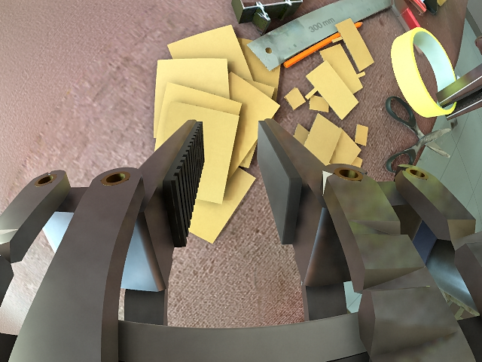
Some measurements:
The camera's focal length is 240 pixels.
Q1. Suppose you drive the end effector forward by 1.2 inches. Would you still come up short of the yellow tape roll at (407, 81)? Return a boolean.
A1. True

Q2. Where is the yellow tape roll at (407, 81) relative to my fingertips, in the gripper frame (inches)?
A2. Right by 5.7 inches / up by 1.6 inches / forward by 2.2 inches

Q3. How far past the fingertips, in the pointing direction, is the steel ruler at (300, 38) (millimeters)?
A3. 171 millimeters

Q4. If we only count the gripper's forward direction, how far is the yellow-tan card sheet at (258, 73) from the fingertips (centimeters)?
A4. 15.3 centimeters

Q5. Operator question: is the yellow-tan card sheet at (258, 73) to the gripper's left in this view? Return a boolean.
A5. False

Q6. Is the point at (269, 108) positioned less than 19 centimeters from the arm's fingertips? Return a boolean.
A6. True

